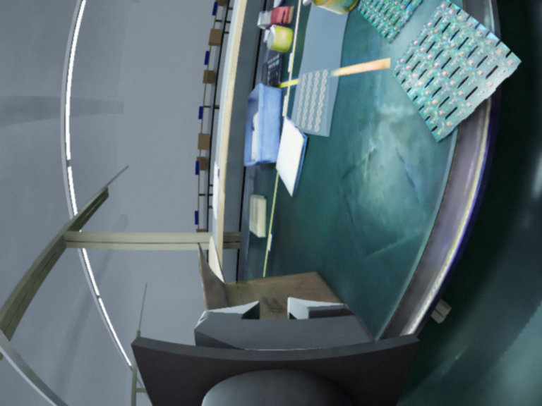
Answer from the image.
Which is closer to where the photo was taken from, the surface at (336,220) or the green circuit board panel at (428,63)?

green circuit board panel at (428,63)

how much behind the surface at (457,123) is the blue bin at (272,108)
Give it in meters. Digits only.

0.488

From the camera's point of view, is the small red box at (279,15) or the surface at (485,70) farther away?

small red box at (279,15)

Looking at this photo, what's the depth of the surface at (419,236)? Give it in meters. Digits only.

0.246

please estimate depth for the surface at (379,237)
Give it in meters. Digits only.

0.315

